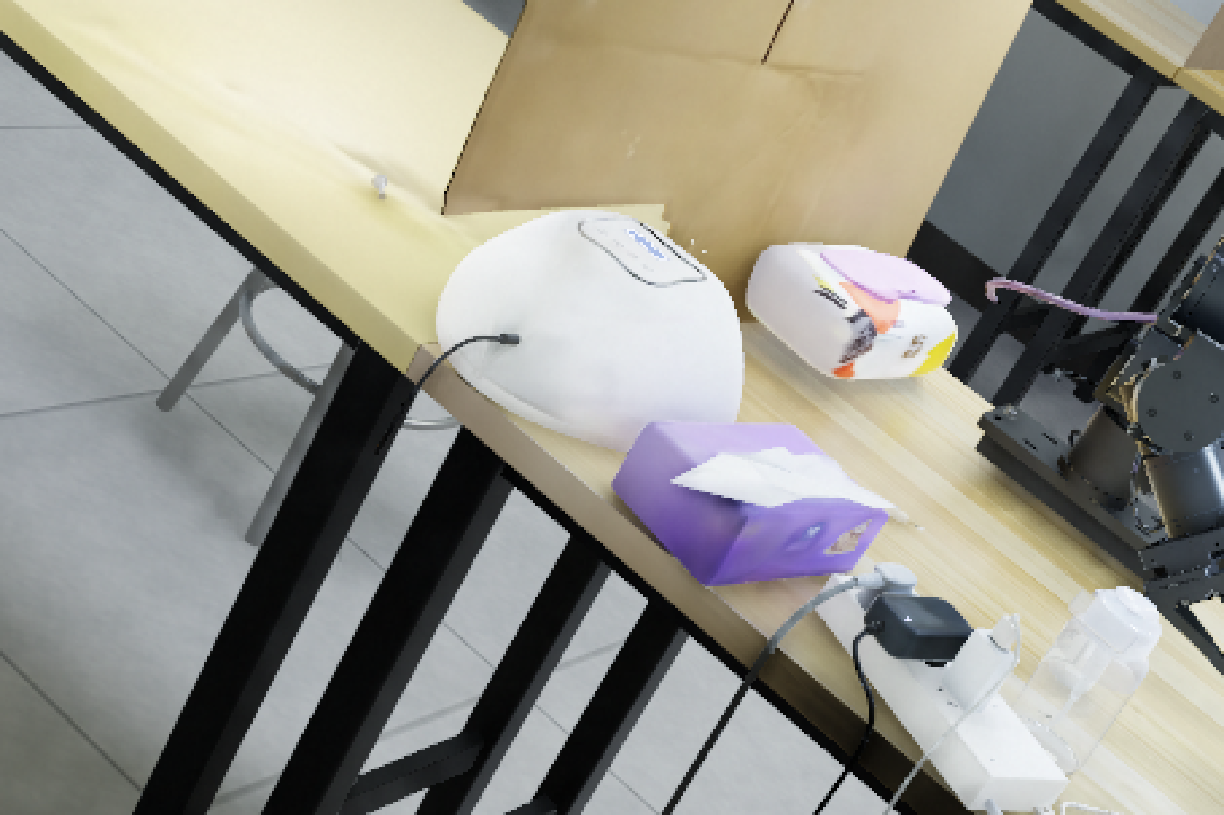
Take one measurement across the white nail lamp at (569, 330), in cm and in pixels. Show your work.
Actual size ≈ 20.6 cm
Edge pixels: (438, 332), (739, 329)
Apparent size = √((739 − 438)² + (332 − 329)²) = 301 px
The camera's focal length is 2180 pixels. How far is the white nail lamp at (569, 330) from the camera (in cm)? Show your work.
Distance = focal length × actual size ÷ apparent size = 2180 × 20.6 ÷ 301 = 149.2 cm
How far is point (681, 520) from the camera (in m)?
1.341
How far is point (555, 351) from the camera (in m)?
1.399
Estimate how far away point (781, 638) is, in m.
1.317
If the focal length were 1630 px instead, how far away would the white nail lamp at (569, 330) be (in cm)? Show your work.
Distance = focal length × actual size ÷ apparent size = 1630 × 20.6 ÷ 301 = 111.6 cm
